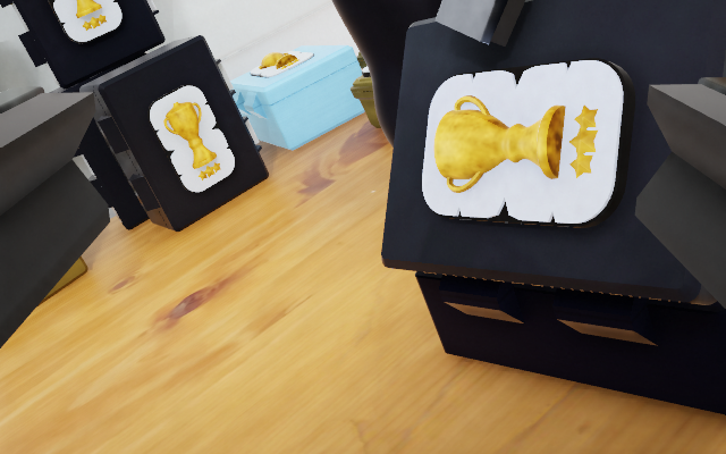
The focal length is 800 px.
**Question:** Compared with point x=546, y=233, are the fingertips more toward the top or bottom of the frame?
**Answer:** The fingertips are closer to the top edge than point x=546, y=233.

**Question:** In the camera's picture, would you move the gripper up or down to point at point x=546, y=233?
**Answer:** Should be down.

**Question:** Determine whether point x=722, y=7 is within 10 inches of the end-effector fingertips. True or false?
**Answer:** true

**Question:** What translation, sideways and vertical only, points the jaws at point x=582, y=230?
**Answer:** I'd say 2.4 inches right and 1.8 inches down.

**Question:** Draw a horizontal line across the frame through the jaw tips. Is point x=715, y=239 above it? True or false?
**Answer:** False.

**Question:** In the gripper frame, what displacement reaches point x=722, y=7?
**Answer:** Shift 3.5 inches right, 0.5 inches up and 3.1 inches forward.

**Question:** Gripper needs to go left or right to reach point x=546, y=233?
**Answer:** My answer: right.

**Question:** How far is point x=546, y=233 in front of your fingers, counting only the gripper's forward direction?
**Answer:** Around 3.5 inches forward.

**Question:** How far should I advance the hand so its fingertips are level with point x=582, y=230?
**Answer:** Looks like 3.2 inches.

